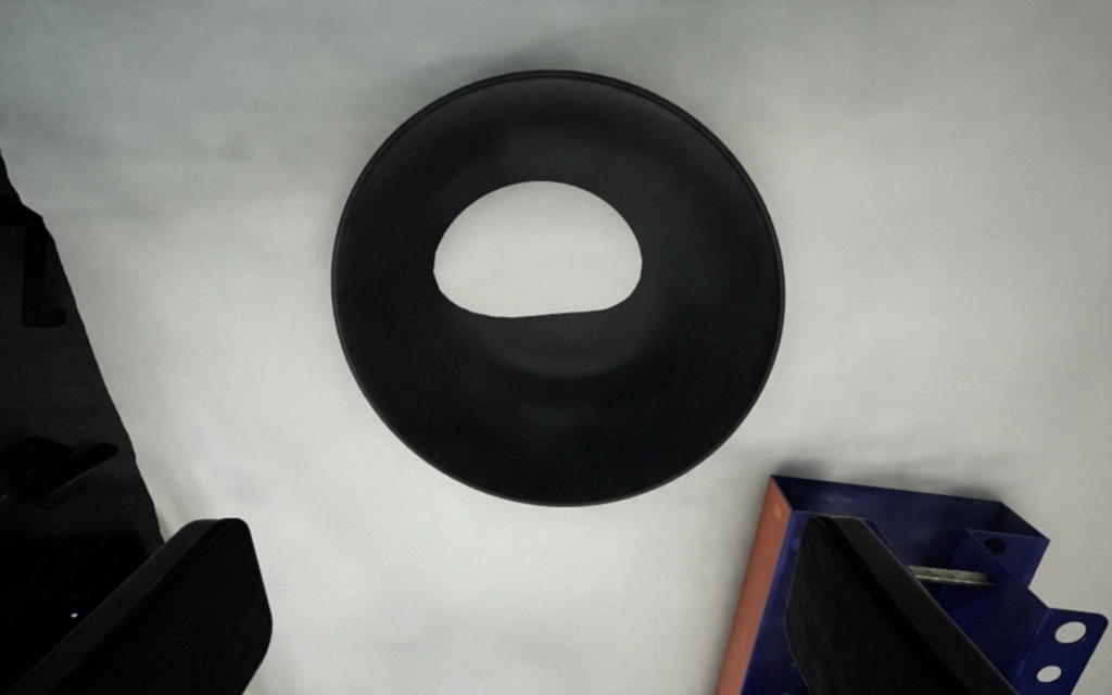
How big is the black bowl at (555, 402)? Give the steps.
Actual span ≈ 17.3 cm
Edges: (331, 288), (785, 288)
Apparent span = 785 − 331 = 454 px
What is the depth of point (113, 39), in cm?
21.1
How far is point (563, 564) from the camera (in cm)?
30.7
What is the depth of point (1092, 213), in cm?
22.9
